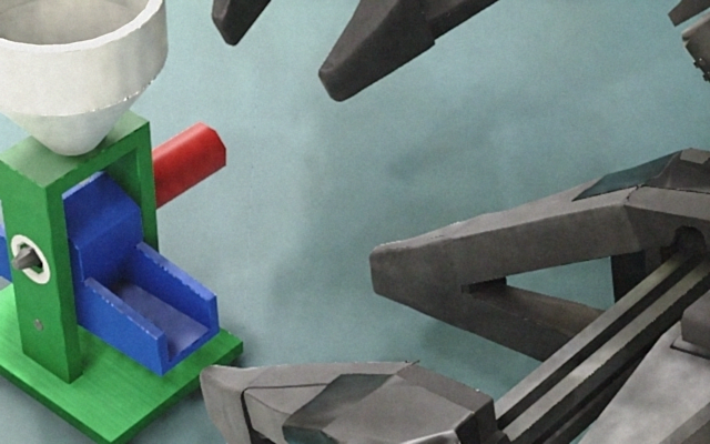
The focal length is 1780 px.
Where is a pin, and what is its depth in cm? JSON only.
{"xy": [174, 178], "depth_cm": 43.5}
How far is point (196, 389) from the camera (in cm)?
44.0
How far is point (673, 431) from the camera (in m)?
0.281
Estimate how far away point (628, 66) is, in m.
0.548
